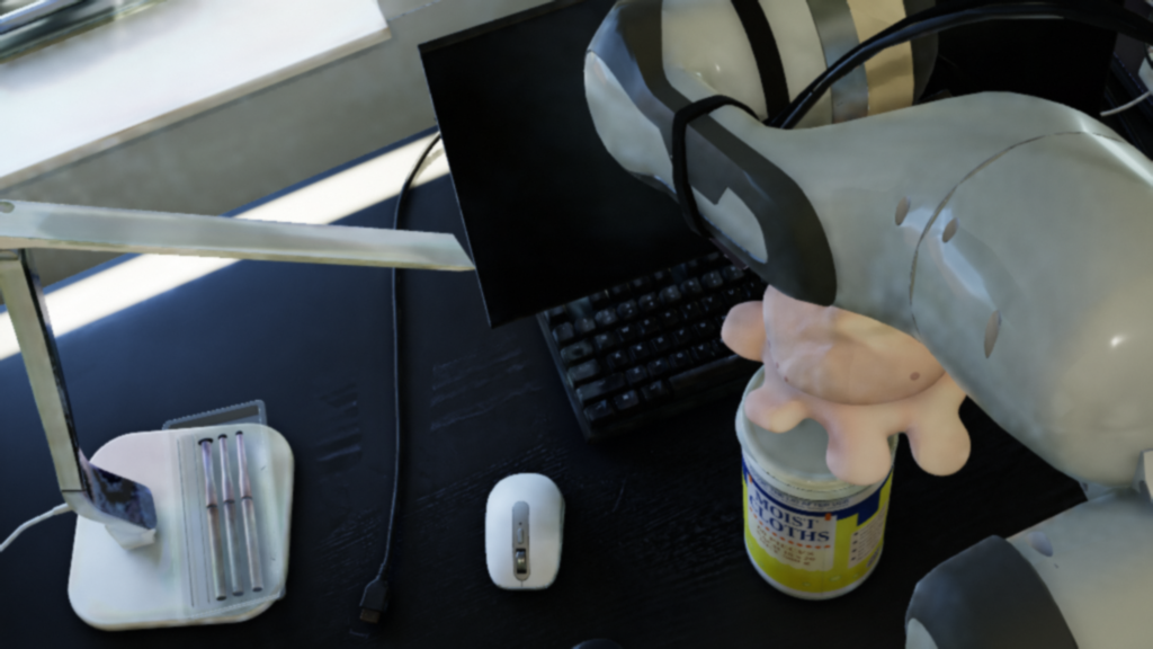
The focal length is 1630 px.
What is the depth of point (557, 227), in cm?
122.9
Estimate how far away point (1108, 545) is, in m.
0.54
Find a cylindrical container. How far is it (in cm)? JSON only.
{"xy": [786, 559], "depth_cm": 119.7}
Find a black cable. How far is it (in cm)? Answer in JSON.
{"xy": [371, 612], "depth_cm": 127.6}
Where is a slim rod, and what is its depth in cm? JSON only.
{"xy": [248, 496], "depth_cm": 132.7}
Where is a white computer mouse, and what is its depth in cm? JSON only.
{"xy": [529, 499], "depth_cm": 128.7}
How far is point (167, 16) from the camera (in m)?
1.58
